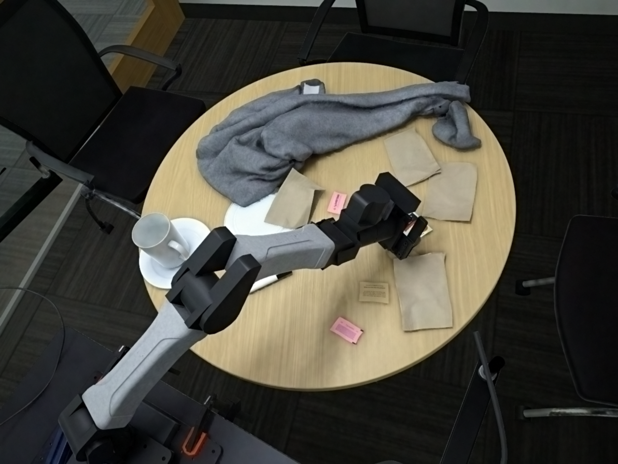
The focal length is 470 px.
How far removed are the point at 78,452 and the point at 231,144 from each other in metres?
0.735

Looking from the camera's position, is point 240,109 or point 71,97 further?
point 71,97

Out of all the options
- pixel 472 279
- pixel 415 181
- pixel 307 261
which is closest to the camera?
pixel 307 261

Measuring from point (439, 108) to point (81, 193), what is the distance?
123.3 centimetres

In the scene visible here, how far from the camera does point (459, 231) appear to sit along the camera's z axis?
3.340 ft

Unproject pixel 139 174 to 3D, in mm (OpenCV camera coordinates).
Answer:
(-587, -200, 1617)

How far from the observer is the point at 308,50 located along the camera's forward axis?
5.229 ft

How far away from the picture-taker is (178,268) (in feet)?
3.623

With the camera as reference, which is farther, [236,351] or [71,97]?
[71,97]

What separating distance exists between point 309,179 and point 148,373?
61.0 cm

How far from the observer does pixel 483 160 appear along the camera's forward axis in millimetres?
1094

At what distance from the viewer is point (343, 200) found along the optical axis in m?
1.109

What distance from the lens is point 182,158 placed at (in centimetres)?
127.8

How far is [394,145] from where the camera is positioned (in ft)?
3.805

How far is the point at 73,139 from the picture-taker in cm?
176.6

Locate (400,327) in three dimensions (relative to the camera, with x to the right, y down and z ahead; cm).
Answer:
(18.4, 19.3, 94.1)

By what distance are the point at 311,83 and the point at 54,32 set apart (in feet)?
3.244
